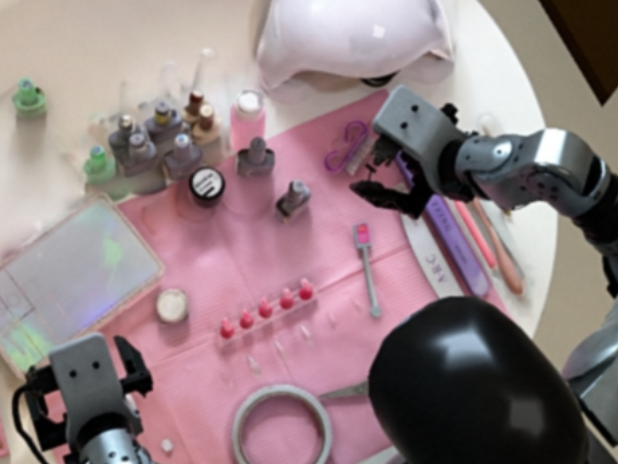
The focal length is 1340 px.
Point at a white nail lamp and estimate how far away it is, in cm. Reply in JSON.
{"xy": [314, 24], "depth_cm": 135.8}
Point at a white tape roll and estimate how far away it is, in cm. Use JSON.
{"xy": [240, 455], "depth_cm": 126.5}
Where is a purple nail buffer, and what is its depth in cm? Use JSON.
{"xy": [468, 278], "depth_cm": 135.5}
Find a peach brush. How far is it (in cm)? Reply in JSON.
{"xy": [511, 272], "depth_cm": 135.5}
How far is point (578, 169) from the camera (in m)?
1.14
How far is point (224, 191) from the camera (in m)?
1.35
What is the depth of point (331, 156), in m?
1.40
